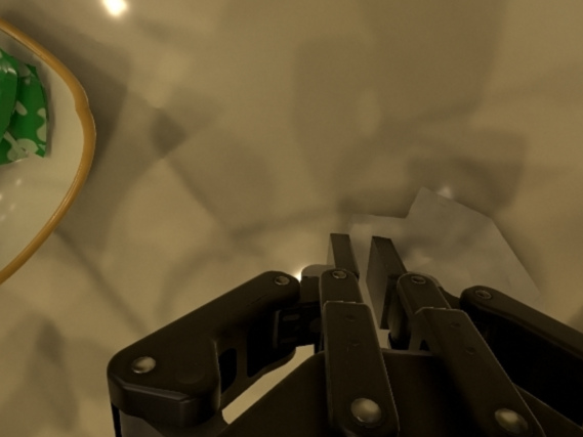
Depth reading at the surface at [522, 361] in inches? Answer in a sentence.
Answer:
The range from the camera to the surface at [522, 361] is 4.5 inches.
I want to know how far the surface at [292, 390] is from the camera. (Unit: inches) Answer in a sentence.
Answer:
The surface at [292, 390] appears at a camera distance of 3.2 inches.
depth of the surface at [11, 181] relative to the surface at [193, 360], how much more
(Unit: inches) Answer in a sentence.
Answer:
The surface at [11, 181] is more remote from the camera than the surface at [193, 360] by 3.2 inches.
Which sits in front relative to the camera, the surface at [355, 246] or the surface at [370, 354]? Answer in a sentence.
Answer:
Comparing how far the surface at [355, 246] and the surface at [370, 354] are from the camera, the nearer is the surface at [370, 354].
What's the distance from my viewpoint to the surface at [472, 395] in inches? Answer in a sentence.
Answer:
From the look of it, the surface at [472, 395] is 2.9 inches from the camera.
